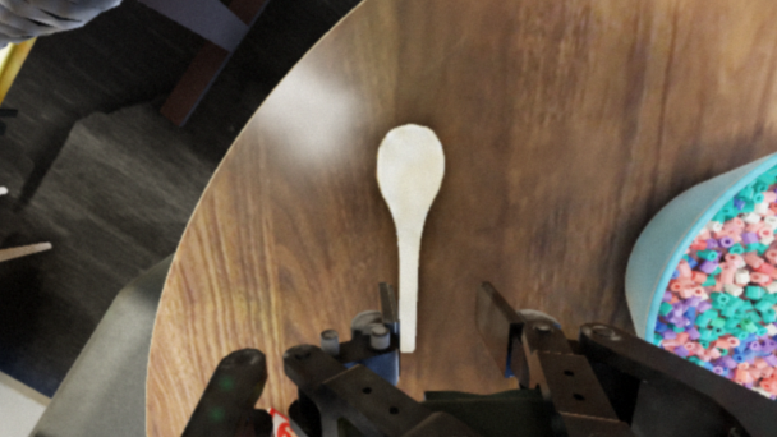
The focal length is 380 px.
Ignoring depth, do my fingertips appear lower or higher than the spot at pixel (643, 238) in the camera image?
Lower.
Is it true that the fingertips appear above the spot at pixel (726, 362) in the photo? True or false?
True.
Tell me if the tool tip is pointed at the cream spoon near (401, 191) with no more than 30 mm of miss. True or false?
False.
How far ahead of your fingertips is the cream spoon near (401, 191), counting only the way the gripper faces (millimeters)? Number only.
63
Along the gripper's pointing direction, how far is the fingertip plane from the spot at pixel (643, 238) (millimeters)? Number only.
54
